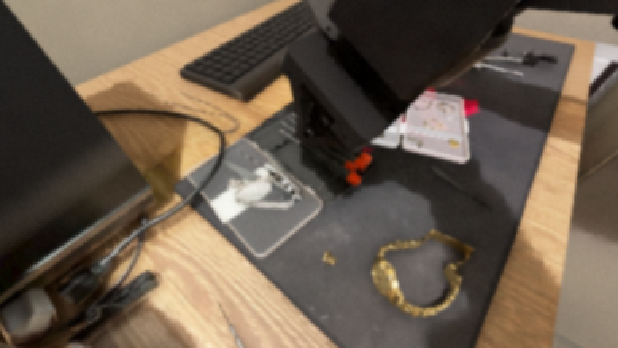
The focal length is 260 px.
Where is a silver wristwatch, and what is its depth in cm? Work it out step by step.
Pixel: (261, 185)
Edge pixels: (236, 189), (299, 189)
Size in the image = 299 - 236 = 63 px
Physical size ≈ 5.9 cm
Depth = focal length * physical size / size in the image = 260 * 5.9 / 63 = 24.3 cm
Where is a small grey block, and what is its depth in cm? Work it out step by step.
Pixel: (27, 313)
Edge pixels: (12, 294), (38, 336)
Size in the image = sqrt((38 - 12)^2 + (336 - 294)^2) = 49 px
Physical size ≈ 3.5 cm
Depth = focal length * physical size / size in the image = 260 * 3.5 / 49 = 18.6 cm
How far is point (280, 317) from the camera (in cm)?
18.5
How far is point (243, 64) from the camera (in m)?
0.392
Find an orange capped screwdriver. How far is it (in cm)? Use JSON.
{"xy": [336, 167], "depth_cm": 25.5}
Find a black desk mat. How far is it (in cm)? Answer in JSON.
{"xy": [396, 344], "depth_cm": 17.0}
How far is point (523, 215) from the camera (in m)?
0.231
